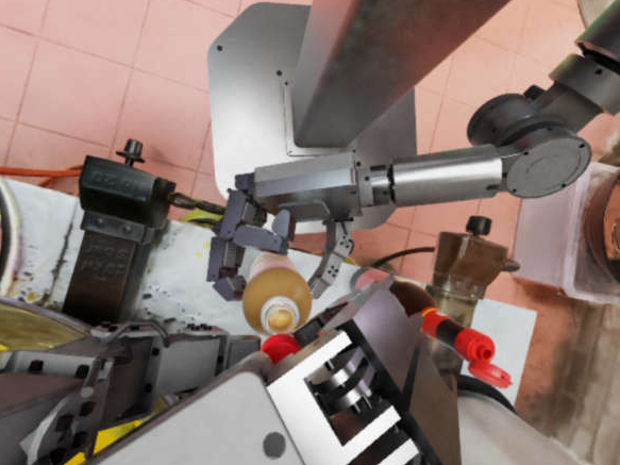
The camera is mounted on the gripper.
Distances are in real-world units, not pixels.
Operator: Calculate the distance from pixel 261,376 to pixel 484,447.
Robot: 38.9 cm.
Operator: Less than 46 cm between the lens and pixel 484,447? Reply YES or NO.
Robot: YES.
Operator: Tell me the distance between the camera and pixel 330,152.
Robot: 64.5 cm.
Operator: How far is pixel 557,127 from where the picture was taken?
Robot: 22.9 cm.
Operator: Could you tell me how far apart pixel 557,127 and pixel 330,152 really are?
Robot: 45.9 cm.
Operator: Estimate the distance between the camera and pixel 251,203.
Robot: 28.2 cm.
Operator: Pixel 261,376 — depth?
Robot: 6.8 cm.
Operator: In this picture, how far from the camera is pixel 243,154?
Robot: 61.8 cm.
